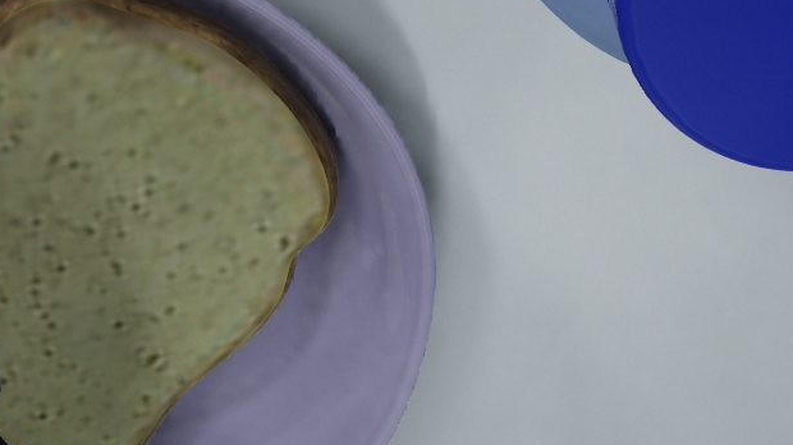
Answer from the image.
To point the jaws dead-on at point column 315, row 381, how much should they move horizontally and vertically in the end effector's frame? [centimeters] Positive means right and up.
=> [-5.1, -14.2]
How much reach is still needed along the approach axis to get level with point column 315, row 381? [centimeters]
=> 26.0
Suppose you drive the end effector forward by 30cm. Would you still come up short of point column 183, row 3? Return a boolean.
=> False
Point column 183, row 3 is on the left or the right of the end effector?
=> left
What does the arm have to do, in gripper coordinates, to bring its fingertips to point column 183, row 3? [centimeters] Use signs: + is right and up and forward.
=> [-7.7, -2.2, 23.7]
